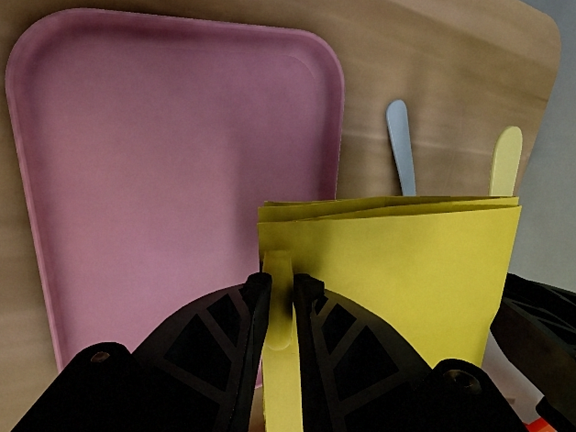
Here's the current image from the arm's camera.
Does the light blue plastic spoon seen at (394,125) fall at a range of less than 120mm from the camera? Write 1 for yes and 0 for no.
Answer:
0
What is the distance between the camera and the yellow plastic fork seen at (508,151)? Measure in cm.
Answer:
18.1cm, roughly.
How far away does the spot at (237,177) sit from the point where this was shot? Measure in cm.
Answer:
Roughly 21.7cm.
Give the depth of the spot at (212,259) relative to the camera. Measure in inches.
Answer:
The camera is 8.9in from the spot at (212,259).
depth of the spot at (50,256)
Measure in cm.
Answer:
The depth is 17.7cm.
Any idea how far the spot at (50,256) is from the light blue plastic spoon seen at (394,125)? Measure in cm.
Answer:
They're about 23.3cm apart.
